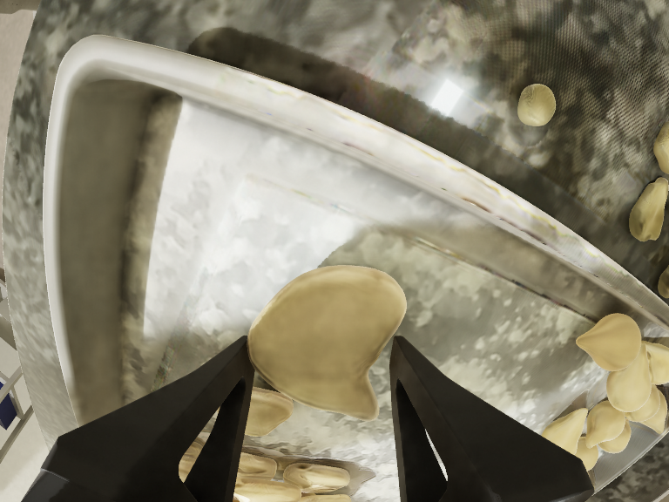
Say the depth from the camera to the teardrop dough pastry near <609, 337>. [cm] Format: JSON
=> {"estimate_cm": 12.0}
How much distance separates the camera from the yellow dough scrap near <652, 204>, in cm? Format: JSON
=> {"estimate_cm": 10.1}
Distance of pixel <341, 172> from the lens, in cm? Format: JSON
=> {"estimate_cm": 11.0}
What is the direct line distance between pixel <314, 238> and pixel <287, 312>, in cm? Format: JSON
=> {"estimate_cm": 3.5}
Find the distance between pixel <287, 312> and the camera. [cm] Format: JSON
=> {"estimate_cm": 9.3}
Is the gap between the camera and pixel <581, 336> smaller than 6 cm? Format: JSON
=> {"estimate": false}
